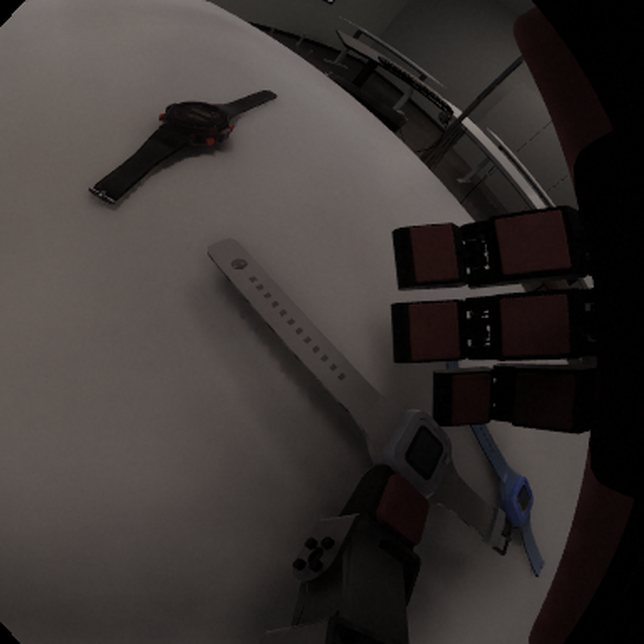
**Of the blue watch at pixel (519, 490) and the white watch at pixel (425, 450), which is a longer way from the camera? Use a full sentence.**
Given the blue watch at pixel (519, 490) and the white watch at pixel (425, 450), the farther one from the lens is the blue watch.

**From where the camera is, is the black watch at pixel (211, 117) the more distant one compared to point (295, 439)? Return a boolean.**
True

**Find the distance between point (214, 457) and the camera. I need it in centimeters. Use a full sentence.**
In camera coordinates, point (214, 457) has a depth of 10.8 cm.

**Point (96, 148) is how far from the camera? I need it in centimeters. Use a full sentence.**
Point (96, 148) lies at roughly 14.0 cm from the camera.

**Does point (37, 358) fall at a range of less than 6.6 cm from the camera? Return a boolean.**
False

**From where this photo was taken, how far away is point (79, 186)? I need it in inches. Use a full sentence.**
Seen from the camera, point (79, 186) lies at a depth of 4.9 in.

